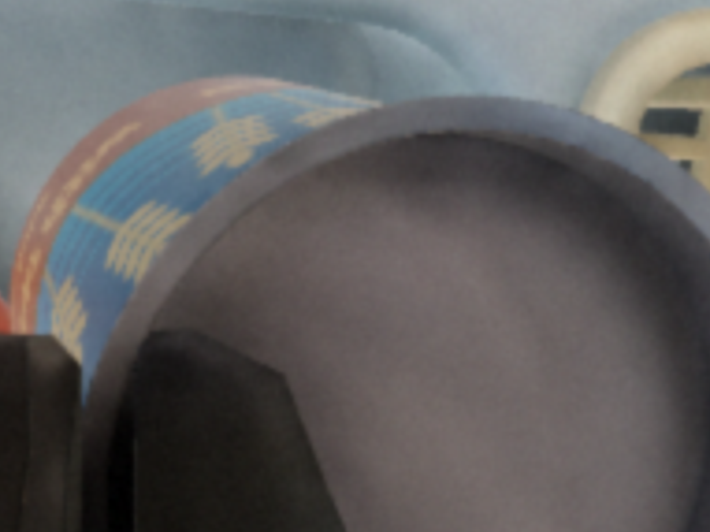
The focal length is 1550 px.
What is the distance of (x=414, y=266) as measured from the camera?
14.2cm

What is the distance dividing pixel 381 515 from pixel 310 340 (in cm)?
1.8

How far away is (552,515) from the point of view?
0.151 meters

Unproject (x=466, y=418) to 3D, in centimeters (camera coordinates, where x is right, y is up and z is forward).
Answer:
(1.0, -1.4, 14.6)

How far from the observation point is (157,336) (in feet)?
0.413

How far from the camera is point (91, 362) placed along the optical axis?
141 millimetres

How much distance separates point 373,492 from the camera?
14.4cm

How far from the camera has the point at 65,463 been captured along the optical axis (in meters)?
0.109

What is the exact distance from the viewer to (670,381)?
0.498ft

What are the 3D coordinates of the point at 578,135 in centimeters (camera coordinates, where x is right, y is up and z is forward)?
(1.8, 1.1, 13.3)

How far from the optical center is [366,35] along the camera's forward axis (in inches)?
11.73

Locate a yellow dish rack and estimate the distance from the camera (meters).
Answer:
(630, 83), 0.253 meters
